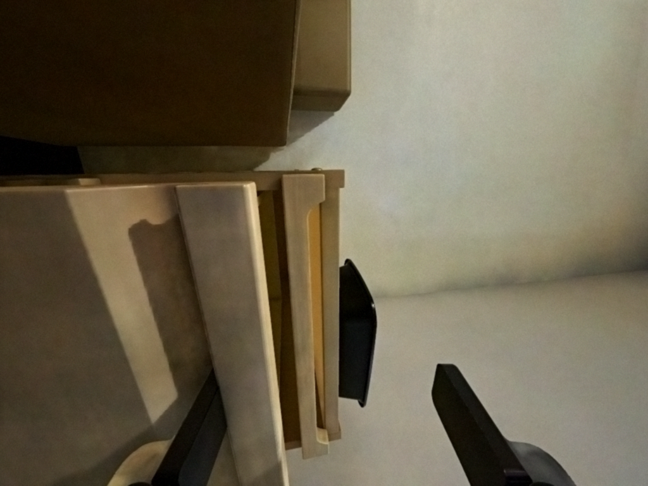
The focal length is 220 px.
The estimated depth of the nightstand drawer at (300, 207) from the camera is 198 millimeters.
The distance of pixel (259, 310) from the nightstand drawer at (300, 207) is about 135 millimeters.
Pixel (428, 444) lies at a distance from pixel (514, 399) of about 243 millimeters.
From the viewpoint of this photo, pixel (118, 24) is 150 millimeters away.
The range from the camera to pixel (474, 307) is 831 millimeters.
